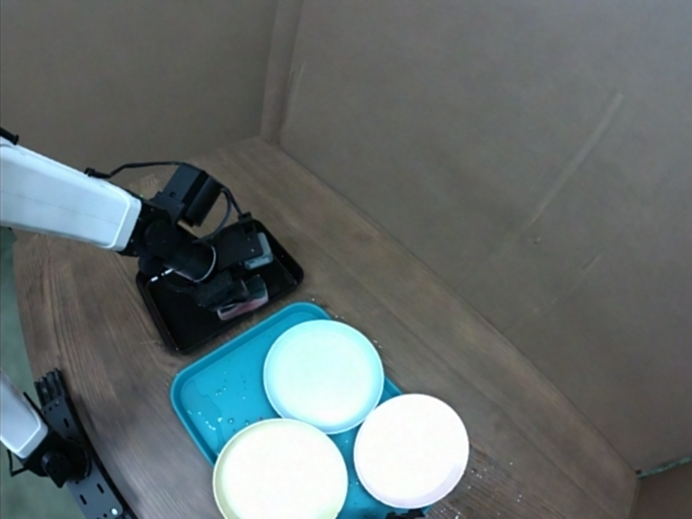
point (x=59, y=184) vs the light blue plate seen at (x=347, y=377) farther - the light blue plate seen at (x=347, y=377)
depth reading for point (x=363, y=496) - 345 millimeters
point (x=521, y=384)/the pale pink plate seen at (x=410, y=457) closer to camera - the pale pink plate seen at (x=410, y=457)
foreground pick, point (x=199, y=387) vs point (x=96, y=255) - point (x=199, y=387)
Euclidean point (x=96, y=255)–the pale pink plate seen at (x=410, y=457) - 697 millimeters
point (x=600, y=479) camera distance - 385 millimeters
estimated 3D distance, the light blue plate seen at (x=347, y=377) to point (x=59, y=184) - 443 millimeters
